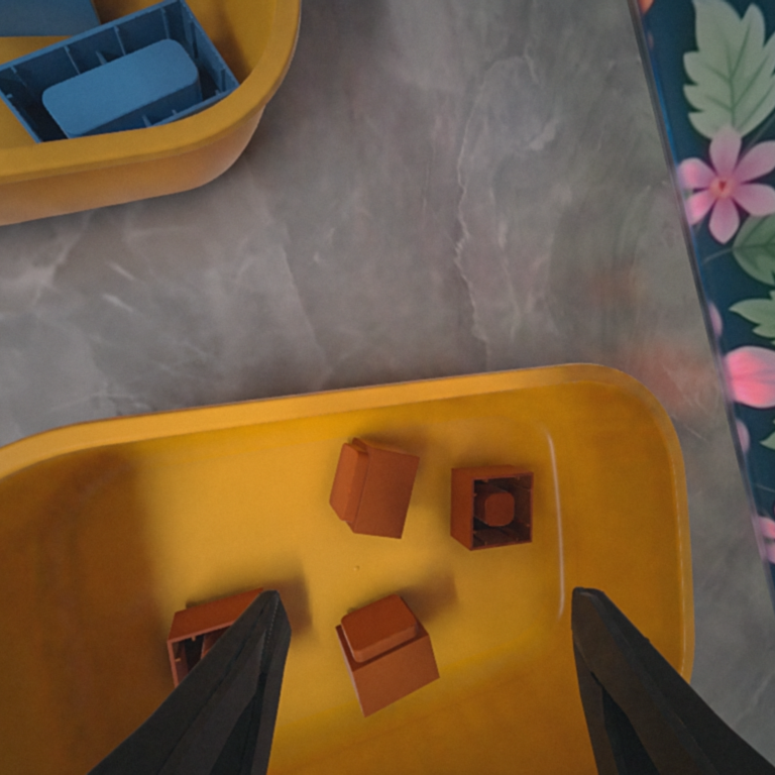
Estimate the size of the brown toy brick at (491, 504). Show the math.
Physical span ≈ 3.7 cm
Endpoints: (491, 465), (491, 547)
Span in pixels = 547 - 465 = 82 px
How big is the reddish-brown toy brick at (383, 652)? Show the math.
Physical span ≈ 3.4 cm
Endpoints: (347, 669), (428, 633)
Span in pixels = √((428 - 347)² + (669 - 633)²) = 89 px
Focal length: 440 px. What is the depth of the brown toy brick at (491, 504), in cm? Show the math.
Depth = focal length × physical span / span in pixels = 440 × 3.7 / 82 = 19.9 cm
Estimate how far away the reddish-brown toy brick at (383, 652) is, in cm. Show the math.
Depth = focal length × physical span / span in pixels = 440 × 3.4 / 89 = 16.8 cm
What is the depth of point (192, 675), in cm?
7.0
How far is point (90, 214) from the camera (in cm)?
15.9
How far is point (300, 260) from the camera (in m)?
0.185
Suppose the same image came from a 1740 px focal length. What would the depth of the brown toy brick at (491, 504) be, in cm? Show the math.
Depth = focal length × physical span / span in pixels = 1740 × 3.7 / 82 = 78.5 cm
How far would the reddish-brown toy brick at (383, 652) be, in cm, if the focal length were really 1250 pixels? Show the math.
Depth = focal length × physical span / span in pixels = 1250 × 3.4 / 89 = 47.8 cm
